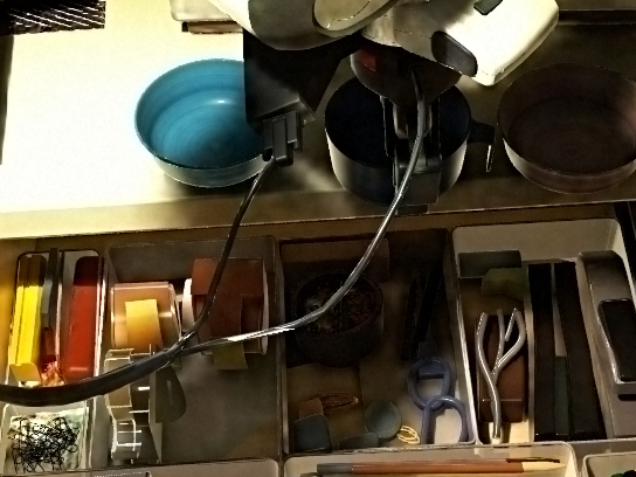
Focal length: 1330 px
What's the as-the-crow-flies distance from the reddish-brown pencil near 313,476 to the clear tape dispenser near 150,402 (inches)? 5.6
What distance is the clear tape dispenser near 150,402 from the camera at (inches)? 41.0
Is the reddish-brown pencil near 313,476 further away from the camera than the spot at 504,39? yes
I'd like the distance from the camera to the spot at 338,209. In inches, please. 40.2
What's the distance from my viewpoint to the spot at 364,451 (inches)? 40.3
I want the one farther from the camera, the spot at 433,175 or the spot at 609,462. spot at 609,462
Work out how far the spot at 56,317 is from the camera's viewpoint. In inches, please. 44.2
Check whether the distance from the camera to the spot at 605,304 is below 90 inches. yes
